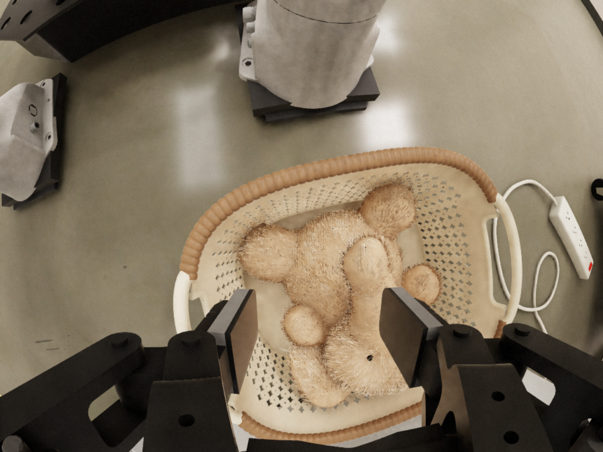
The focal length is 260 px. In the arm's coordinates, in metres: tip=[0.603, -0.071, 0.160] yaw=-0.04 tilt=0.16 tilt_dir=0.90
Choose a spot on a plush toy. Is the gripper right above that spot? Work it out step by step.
Plush toy: at (325, 265)
Spot straight below the gripper: (293, 262)
Offset right in the image ≈ 0.029 m
Offset up in the image ≈ 0.000 m
Image right, in the arm's axes = (cos(yaw), sin(yaw)) = (cos(-0.04), sin(-0.04)) = (0.999, -0.040)
Image up, in the arm's axes = (-sin(yaw), cos(yaw)) = (0.040, 0.999)
Move = offset right × image right + offset up × image up = 0.029 × (0.999, -0.040) + 0.000 × (0.040, 0.999) = (0.029, -0.001) m
New position = tip + move = (0.603, -0.071) + (0.029, -0.001) = (0.632, -0.072) m
Distance to move = √(0.029² + (-0.001)²) = 0.029 m
Lined up (within 0.02 m)? 0.029 ≥ 0.02, so no
